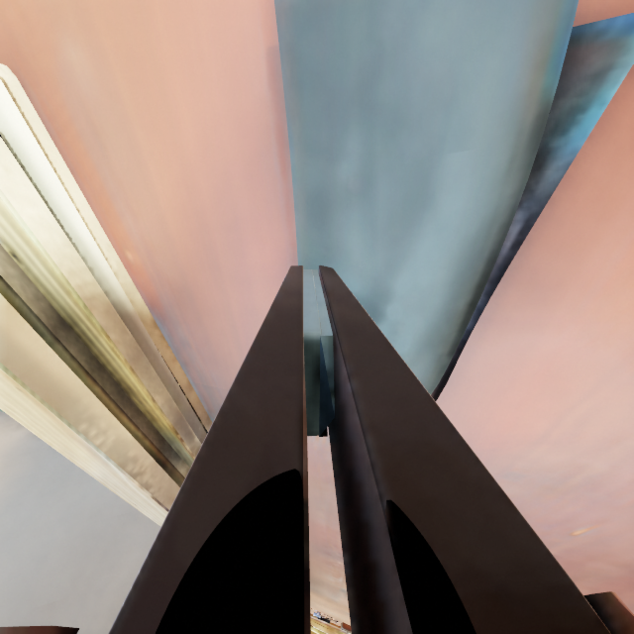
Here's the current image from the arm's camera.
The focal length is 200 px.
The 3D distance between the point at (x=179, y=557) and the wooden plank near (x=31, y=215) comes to 105 millimeters.
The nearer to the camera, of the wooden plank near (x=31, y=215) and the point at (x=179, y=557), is the point at (x=179, y=557).
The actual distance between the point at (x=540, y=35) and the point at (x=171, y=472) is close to 220 millimeters.
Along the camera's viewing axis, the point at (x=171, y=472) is 133 millimeters out.
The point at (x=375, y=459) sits 15 millimeters from the camera.
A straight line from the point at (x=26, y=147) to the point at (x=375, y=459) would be 127 millimeters long.
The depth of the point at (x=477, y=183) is 36 millimeters.
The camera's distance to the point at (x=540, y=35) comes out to 27 millimeters.
